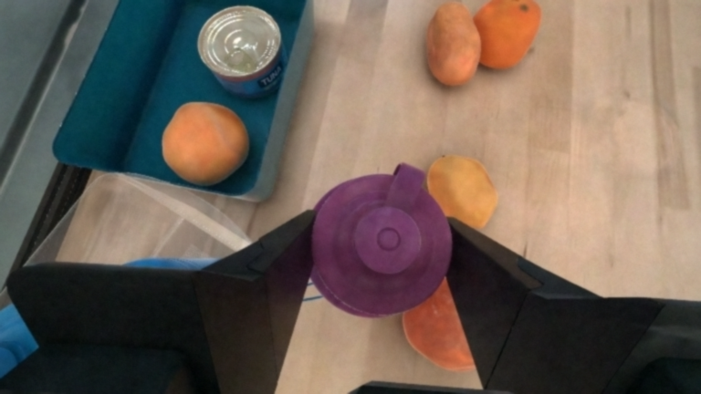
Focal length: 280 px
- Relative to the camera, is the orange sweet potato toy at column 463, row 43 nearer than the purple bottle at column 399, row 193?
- Nope.
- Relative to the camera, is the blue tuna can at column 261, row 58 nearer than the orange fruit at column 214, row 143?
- Nope.
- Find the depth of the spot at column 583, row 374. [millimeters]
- That's 46 mm.
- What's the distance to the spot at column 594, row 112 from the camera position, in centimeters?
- I'd say 31.9 cm.
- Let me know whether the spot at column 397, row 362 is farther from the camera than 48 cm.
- Nope.
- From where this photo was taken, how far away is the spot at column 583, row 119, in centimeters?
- Close to 31.7 cm.
